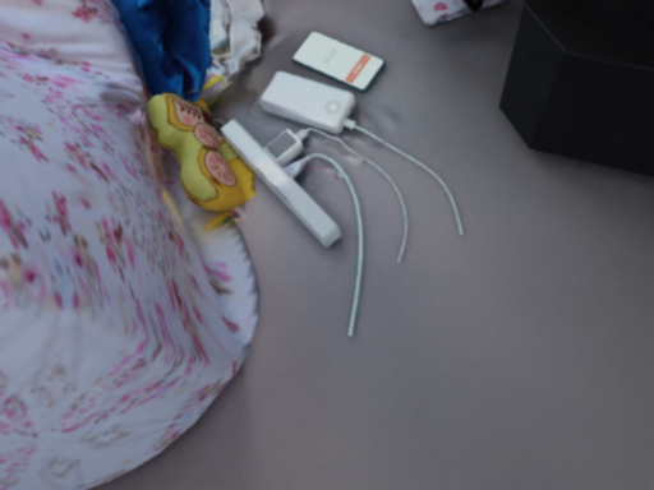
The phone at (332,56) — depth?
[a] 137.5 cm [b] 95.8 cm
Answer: b
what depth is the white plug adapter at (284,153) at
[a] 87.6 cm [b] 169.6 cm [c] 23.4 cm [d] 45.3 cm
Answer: a
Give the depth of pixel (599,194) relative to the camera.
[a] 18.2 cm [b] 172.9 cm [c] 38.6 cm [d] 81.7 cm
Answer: d
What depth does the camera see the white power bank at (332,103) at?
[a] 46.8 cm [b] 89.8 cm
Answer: b
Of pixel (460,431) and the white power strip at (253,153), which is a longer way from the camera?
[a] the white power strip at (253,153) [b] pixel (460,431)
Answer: a
